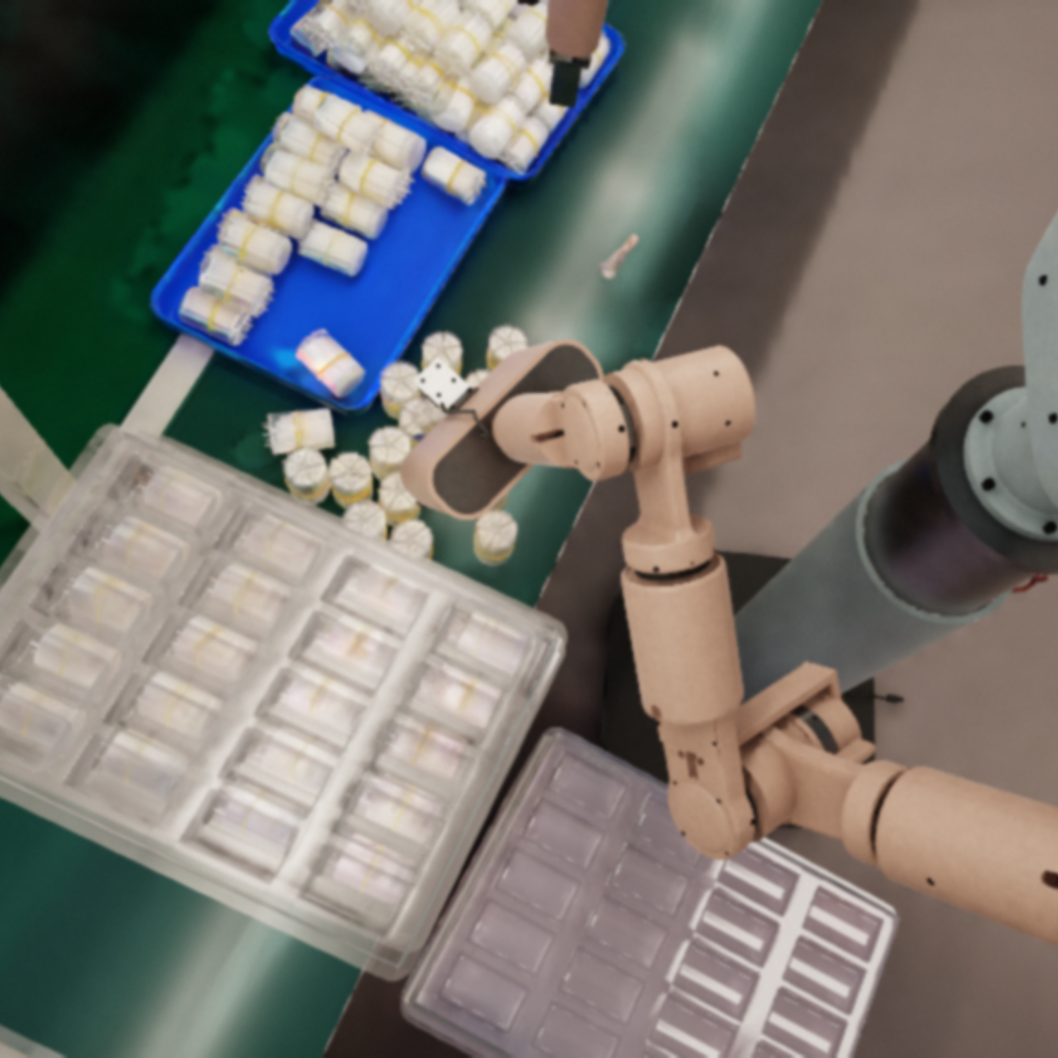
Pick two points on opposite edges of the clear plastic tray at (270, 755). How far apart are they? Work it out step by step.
Physical size ≈ 30.6 cm
Edge pixels: (143, 864), (312, 516)
Apparent size = sqrt((312 - 143)^2 + (864 - 516)^2) = 387 px
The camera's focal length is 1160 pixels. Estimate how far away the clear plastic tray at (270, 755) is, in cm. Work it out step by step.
Distance from the camera = focal length * physical size / apparent size = 1160 * 30.6 / 387 = 91.7 cm
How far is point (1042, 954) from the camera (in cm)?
187.0
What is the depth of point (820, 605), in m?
1.272
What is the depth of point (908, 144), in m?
2.342
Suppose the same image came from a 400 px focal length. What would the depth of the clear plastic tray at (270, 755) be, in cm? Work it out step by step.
Distance from the camera = focal length * physical size / apparent size = 400 * 30.6 / 387 = 31.6 cm
